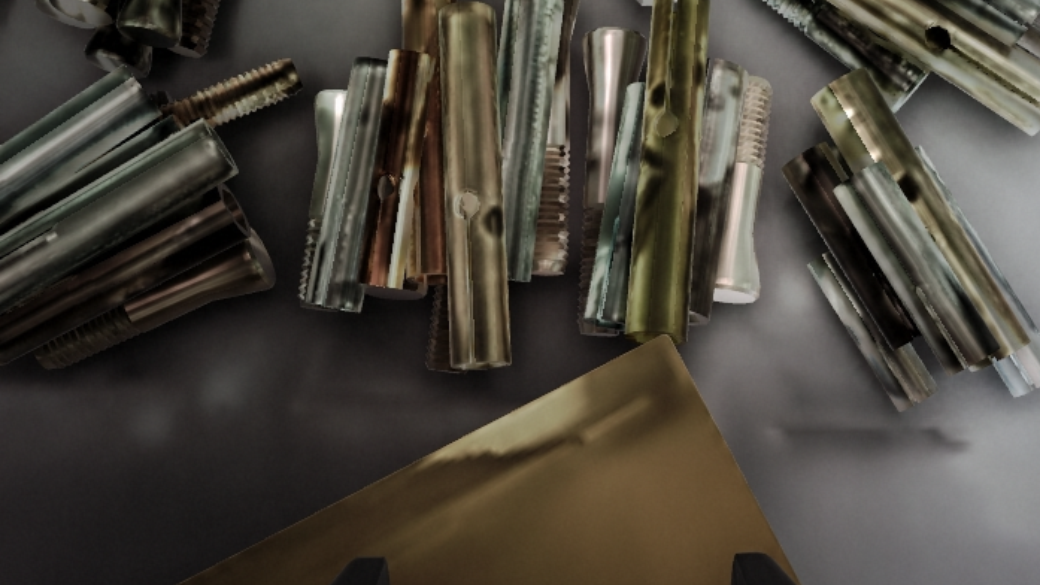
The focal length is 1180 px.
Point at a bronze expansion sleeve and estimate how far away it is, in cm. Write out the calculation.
Position in the image: (485, 302)
Edges: (464, 1), (481, 369)
Apparent size = √((481 - 464)² + (369 - 1)²) = 368 px
True size ≈ 6.0 cm
Depth = focal length × true size / apparent size = 1180 × 6.0 / 368 = 19.2 cm
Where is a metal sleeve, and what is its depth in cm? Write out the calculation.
Position in the image: (890, 238)
Edges: (856, 173), (975, 363)
Apparent size = √((975 - 856)² + (363 - 173)²) = 224 px
True size ≈ 3.5 cm
Depth = focal length × true size / apparent size = 1180 × 3.5 / 224 = 18.4 cm
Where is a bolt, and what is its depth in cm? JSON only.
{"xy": [135, 21], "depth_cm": 19.6}
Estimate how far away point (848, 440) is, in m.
0.203
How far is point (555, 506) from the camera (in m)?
0.147
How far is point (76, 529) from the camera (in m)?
0.200
